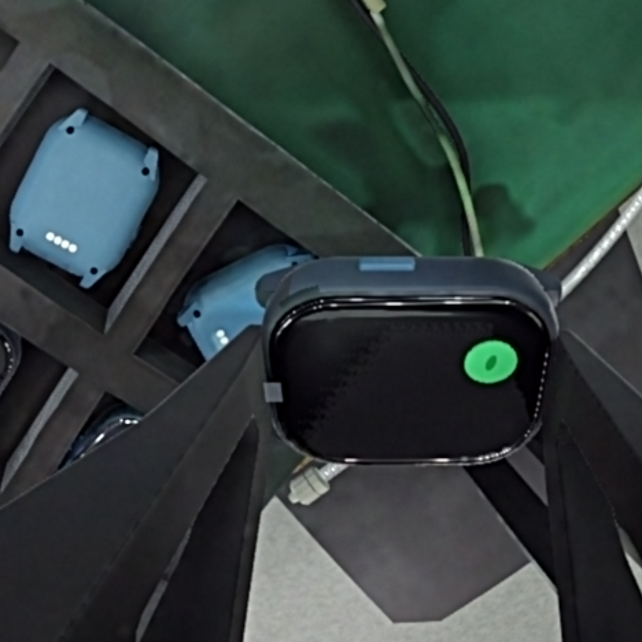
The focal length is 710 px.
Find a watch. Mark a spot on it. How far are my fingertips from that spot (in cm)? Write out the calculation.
Where the fingertips would meet: pixel (408, 357), depth ≈ 11.2 cm
Watch: pixel (361, 350), depth ≈ 10.2 cm
Forward = object depth - fingertip depth = 10.2 - 11.2 = -1.0 cm
Right of the fingertips ≈ -0.7 cm
Down from the fingertips ≈ -0.3 cm
Distance = √(forward² + right² + down²) = √((-1.0)² + (-0.7)² + (-0.3)²) = 1.3 cm
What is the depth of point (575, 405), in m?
0.09
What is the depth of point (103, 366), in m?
0.20
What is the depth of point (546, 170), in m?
0.27
